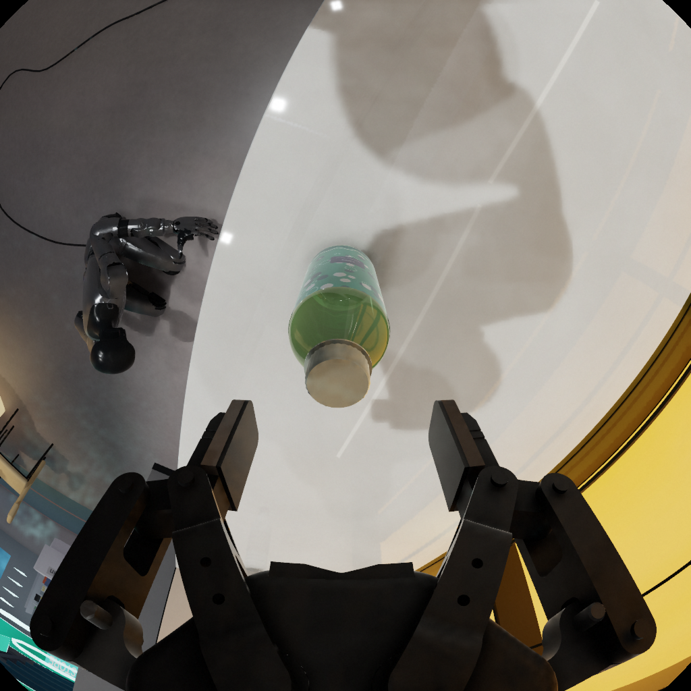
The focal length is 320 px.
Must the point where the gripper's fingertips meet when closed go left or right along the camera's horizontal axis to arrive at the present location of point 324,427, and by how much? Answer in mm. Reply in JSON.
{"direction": "left", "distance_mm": 24}

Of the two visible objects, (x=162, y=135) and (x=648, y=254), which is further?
(x=162, y=135)

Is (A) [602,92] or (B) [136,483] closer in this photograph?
(B) [136,483]

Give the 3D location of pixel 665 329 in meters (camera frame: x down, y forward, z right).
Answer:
(-0.023, 0.302, 0.462)

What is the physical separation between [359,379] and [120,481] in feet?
0.341

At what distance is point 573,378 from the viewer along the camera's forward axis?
341mm

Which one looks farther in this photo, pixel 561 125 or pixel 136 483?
pixel 561 125

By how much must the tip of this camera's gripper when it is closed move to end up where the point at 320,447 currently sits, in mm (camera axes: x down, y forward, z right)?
(100, 271, -30)

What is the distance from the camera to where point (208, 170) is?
3.060 ft

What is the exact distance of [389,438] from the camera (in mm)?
384

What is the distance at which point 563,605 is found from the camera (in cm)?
4.9

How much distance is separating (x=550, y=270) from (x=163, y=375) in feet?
5.129

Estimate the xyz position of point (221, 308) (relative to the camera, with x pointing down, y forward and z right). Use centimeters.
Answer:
(-3.6, 29.4, -11.9)

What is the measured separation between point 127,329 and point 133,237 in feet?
1.642

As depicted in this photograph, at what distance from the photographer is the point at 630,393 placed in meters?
0.358

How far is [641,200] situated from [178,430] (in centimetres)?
194.0

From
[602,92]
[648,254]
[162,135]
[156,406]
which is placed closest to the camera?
[602,92]

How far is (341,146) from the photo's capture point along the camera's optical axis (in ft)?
0.727

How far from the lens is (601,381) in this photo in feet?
1.135

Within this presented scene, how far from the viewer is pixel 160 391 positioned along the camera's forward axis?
4.699 feet

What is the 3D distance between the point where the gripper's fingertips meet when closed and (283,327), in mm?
198

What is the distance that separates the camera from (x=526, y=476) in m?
0.446

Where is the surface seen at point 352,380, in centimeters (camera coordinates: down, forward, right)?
(1.6, 14.4, 0.3)

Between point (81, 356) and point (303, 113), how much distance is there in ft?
5.893

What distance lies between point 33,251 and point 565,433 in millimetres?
2060

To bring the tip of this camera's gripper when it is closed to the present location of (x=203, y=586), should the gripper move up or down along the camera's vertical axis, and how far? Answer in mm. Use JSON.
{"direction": "down", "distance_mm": 17}

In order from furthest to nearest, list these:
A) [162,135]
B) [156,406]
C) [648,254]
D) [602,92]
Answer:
[156,406] → [162,135] → [648,254] → [602,92]
